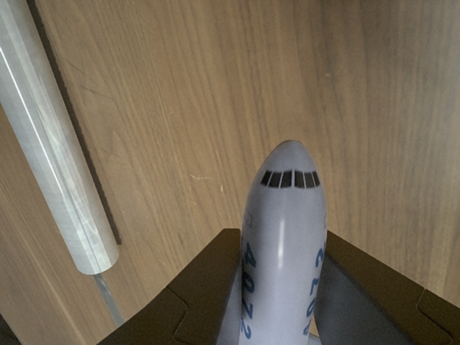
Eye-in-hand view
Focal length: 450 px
<question>Distance between end-effector fingertips and the long pale grey cylinder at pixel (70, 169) (inches)?</question>
<answer>12.0 in</answer>
